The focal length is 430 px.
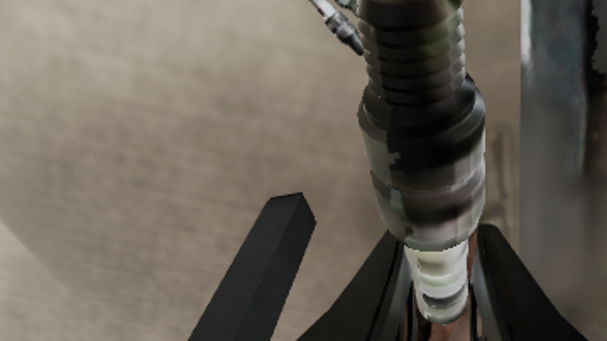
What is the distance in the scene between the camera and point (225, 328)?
388 millimetres

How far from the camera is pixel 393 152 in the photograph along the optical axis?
56mm

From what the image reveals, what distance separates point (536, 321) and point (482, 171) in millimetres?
22

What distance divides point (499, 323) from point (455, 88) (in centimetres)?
3.3

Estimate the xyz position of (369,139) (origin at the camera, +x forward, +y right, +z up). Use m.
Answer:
(0.059, 0.009, 0.004)

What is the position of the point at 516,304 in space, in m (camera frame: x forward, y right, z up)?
(0.063, 0.032, -0.020)

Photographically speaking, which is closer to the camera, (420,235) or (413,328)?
(420,235)

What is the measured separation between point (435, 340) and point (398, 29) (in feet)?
1.369

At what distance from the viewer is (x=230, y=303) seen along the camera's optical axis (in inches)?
16.09

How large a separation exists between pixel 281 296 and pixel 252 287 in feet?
0.123

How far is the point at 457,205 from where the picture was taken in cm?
6.1

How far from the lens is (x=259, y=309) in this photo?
1.334 feet

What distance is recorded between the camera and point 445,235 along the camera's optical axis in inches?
2.57

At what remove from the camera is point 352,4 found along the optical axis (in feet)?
1.110

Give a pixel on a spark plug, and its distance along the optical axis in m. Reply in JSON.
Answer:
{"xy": [425, 61], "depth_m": 0.048}

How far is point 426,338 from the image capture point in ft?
1.351

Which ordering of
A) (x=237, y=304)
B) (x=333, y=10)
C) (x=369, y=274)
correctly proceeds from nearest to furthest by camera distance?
(x=369, y=274), (x=333, y=10), (x=237, y=304)

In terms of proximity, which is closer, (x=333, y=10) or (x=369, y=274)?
(x=369, y=274)
